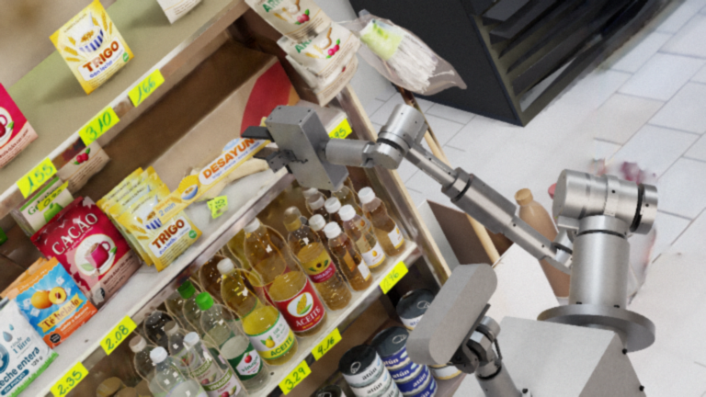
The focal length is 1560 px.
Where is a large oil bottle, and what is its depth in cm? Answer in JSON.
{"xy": [264, 247], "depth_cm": 289.1}
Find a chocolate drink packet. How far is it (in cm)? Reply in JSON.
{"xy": [77, 238], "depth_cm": 274.8}
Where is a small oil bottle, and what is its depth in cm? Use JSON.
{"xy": [391, 243], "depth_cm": 307.5}
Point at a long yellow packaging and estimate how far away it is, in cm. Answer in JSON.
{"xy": [236, 157], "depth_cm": 271.1}
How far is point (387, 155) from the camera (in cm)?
249.9
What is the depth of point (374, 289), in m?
3.069
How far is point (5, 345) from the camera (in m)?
2.645
